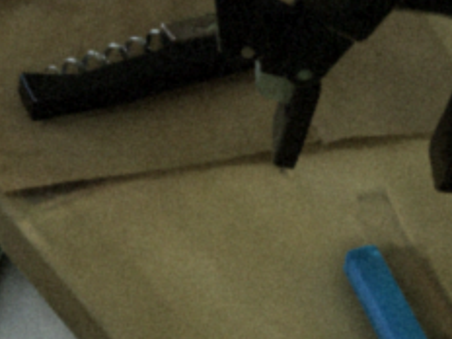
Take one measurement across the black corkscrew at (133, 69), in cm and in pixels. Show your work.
True size ≈ 2.5 cm
Opposite edges: (126, 42), (142, 99)
Apparent size = √((142 - 126)² + (99 - 42)²) = 59 px
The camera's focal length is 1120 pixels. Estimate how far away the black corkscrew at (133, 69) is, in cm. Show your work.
Distance from the camera = focal length · true size / apparent size = 1120 · 2.5 / 59 = 47.5 cm
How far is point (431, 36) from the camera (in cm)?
50.6
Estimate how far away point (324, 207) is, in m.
0.42
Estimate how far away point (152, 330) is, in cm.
36.6
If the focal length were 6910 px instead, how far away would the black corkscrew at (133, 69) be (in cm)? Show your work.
Distance from the camera = focal length · true size / apparent size = 6910 · 2.5 / 59 = 292.8 cm
